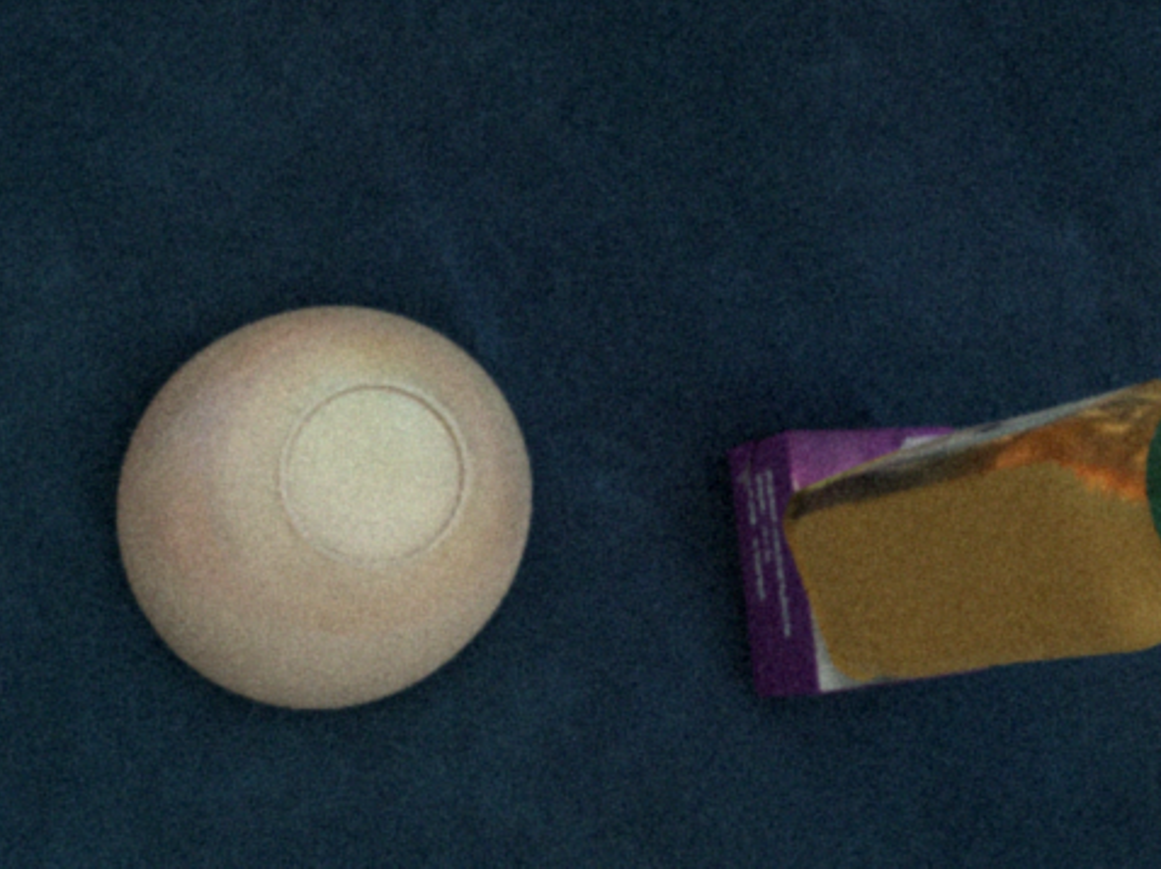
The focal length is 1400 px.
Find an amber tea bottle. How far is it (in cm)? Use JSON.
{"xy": [1018, 561], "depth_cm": 33.9}
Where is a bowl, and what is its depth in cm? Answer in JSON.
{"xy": [346, 510], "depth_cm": 35.6}
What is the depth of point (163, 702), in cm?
37.7
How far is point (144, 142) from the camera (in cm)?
41.5
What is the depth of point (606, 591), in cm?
44.1
